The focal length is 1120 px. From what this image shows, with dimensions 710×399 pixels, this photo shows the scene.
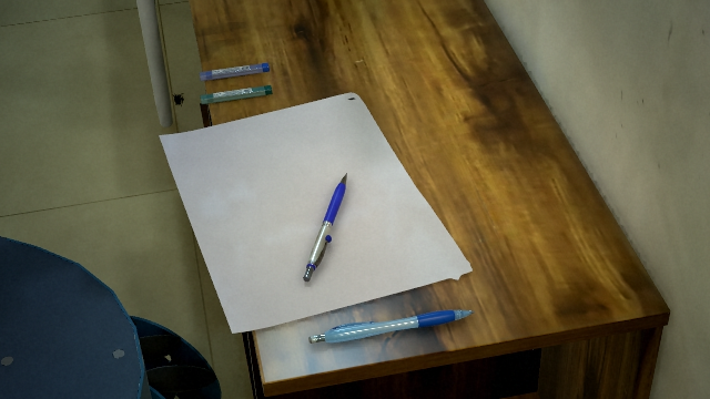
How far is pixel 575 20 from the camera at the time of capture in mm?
1055

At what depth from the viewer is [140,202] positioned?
176.5cm

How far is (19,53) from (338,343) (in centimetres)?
141.6

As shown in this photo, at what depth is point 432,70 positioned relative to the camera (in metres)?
1.218

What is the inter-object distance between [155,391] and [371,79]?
0.418 m

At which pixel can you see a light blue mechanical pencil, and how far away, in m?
(358, 329), 0.908 m

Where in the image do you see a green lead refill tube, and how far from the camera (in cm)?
[233, 94], 118.5 cm

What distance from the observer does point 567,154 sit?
1.094 meters

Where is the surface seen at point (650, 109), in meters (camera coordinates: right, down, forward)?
(0.241, -0.074, 0.913)

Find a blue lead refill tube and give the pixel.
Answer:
[244, 69]

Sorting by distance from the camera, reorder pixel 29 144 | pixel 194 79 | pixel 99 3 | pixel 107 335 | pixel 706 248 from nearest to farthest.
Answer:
pixel 706 248, pixel 107 335, pixel 29 144, pixel 194 79, pixel 99 3

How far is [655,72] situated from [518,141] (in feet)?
0.778

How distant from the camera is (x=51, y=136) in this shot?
75.20 inches

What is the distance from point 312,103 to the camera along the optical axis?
1.171 meters

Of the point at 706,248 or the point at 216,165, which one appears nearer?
the point at 706,248

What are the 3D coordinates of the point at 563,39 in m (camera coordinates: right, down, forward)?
(0.203, -0.157, 1.096)

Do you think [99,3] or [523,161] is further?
[99,3]

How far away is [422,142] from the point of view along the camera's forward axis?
1118mm

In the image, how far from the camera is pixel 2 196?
1.789 m

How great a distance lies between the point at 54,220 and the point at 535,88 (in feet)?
2.861
